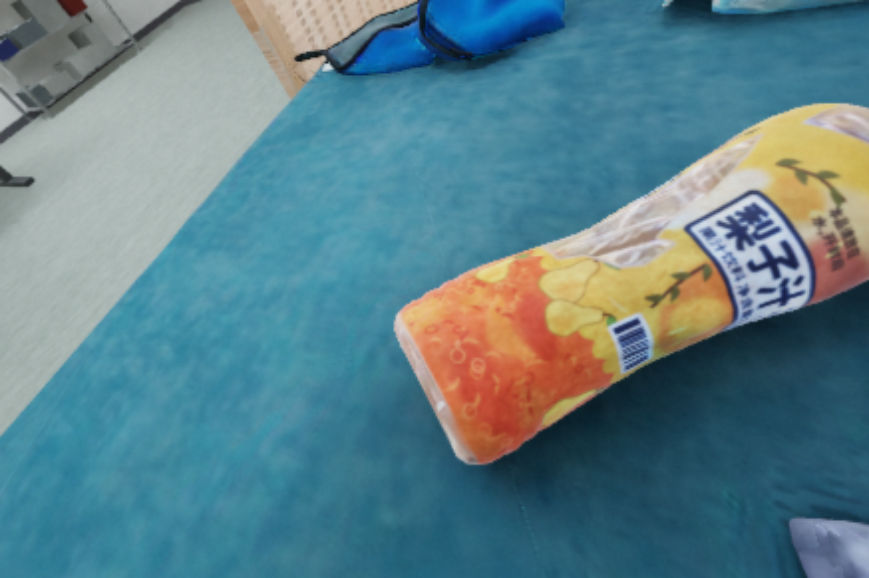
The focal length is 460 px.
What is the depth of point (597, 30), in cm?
37.1
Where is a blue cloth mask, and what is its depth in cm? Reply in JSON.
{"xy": [456, 26], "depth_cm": 39.6}
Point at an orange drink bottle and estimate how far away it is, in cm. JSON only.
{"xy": [762, 239], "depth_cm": 14.6}
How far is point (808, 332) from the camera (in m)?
0.173
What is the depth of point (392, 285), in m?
0.268
